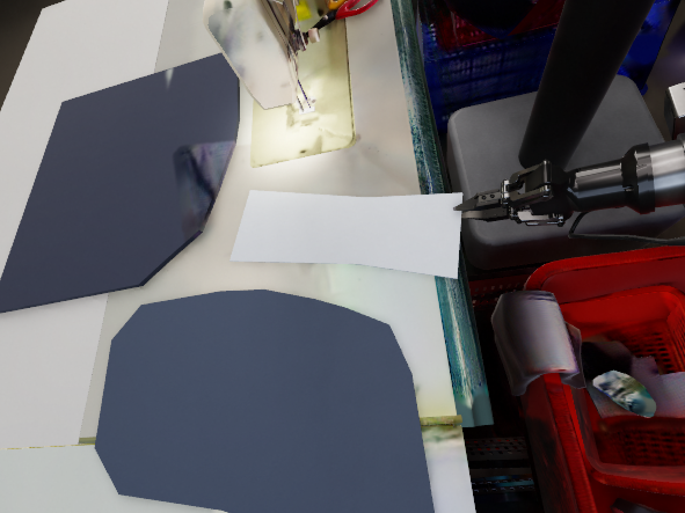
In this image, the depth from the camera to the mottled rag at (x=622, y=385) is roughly 60.4 centimeters.
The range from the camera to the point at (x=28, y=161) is 76.8 centimeters.
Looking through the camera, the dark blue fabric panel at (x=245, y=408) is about 44.4 centimeters away.
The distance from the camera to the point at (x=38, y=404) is 53.1 centimeters.
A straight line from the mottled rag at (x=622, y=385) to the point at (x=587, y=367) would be 6.2 centimeters long.
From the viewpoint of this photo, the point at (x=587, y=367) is 65.8 centimeters away.
